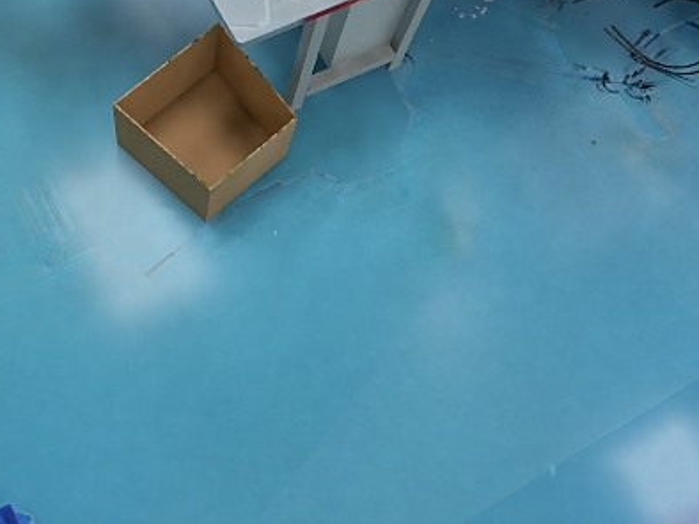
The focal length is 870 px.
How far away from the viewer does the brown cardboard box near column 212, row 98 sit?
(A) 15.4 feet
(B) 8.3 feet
B
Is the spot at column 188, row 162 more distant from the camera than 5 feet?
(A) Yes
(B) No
A
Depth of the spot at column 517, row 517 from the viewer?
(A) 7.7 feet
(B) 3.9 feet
A
